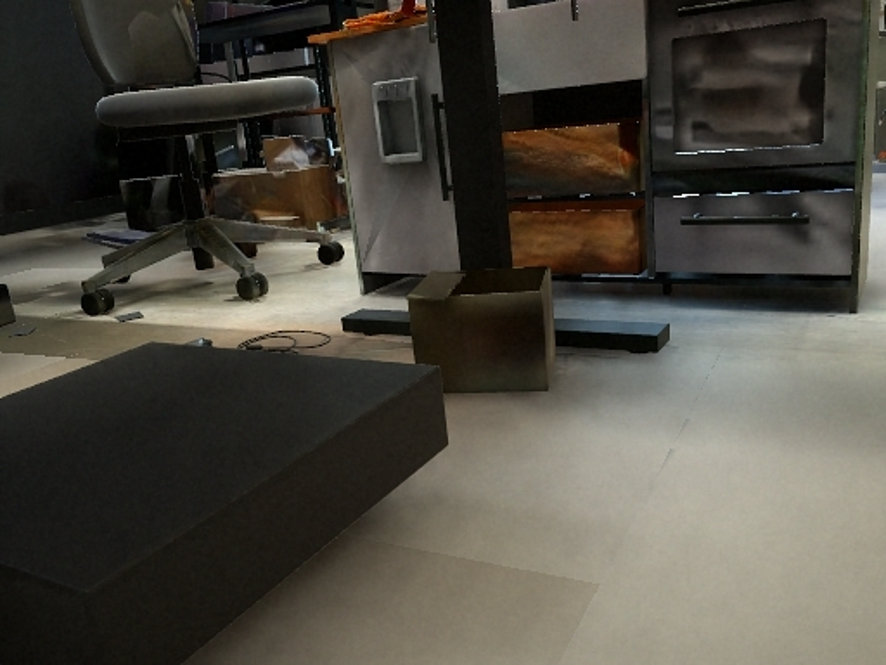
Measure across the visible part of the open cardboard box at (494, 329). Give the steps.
True size ≈ 21.2 cm
Endpoints: (412, 334), (553, 327)
Apparent size = √((553 - 412)² + (334 - 327)²) = 141 px
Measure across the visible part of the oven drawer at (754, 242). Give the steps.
True size ≈ 13.9 cm
Endpoints: (754, 192), (754, 273)
Apparent size = 273 - 192 = 81 px
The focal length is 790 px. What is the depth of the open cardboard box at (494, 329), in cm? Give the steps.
Distance = focal length × true size / apparent size = 790 × 21.2 / 141 = 118.8 cm
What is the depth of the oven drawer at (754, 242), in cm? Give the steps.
Distance = focal length × true size / apparent size = 790 × 13.9 / 81 = 135.6 cm
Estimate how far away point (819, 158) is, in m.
1.273
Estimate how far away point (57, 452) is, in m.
0.686
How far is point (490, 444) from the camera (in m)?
0.964
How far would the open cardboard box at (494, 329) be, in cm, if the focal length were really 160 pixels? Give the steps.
Distance = focal length × true size / apparent size = 160 × 21.2 / 141 = 24.1 cm
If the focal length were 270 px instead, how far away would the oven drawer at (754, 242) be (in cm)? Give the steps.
Distance = focal length × true size / apparent size = 270 × 13.9 / 81 = 46.3 cm
